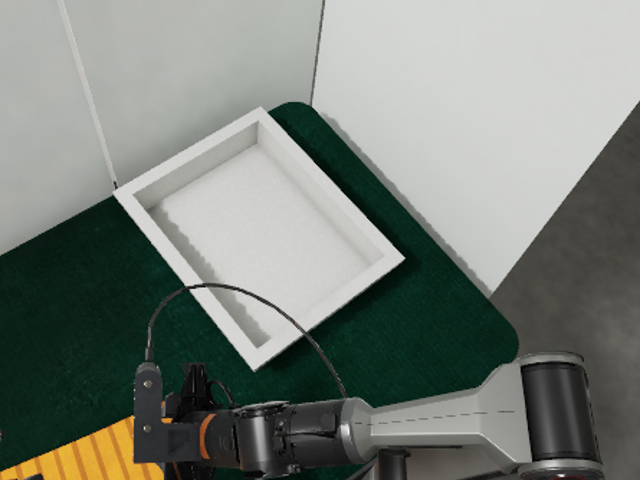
What depth does the camera see the tub @ (281,203) at? 46.6 inches
Say the depth of the spot at (456,314). 44.1 inches
Depth check: is the spot at (33,314) in front of the spot at (330,456) from the camera's point of view? True or false? false
The spot at (161,322) vs the spot at (314,428), which is nearer the lens? the spot at (314,428)
Camera-to-spot at (233,151) range? 47.4 inches
depth of the spot at (370,360) 42.1 inches
